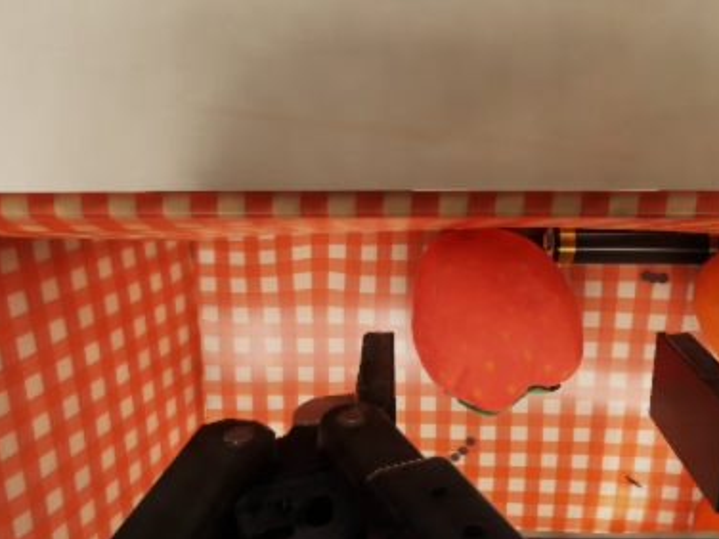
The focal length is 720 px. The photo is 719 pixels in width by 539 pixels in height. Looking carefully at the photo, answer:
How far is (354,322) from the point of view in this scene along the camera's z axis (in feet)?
0.790

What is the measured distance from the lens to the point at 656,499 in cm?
25.3

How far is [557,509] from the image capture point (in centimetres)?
25.8

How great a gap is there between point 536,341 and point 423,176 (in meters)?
0.070

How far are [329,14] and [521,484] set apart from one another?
0.172 m

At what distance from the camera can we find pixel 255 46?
0.225 meters

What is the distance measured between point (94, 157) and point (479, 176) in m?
0.127

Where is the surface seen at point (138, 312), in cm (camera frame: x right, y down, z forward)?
(-6.5, 1.3, 21.2)

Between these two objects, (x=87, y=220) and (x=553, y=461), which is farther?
(x=553, y=461)

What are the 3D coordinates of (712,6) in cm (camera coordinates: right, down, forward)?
(10.6, -7.9, 21.5)

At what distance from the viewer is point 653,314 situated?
23.3 centimetres

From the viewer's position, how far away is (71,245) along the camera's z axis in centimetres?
18.6

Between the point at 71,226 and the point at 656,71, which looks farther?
the point at 656,71

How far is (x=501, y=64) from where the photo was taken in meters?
0.223

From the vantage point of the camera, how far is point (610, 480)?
0.828 feet

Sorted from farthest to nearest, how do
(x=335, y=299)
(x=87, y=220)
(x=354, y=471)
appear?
(x=335, y=299), (x=87, y=220), (x=354, y=471)

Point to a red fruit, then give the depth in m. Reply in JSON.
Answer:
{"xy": [524, 333], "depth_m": 0.192}

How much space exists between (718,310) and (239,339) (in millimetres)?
147
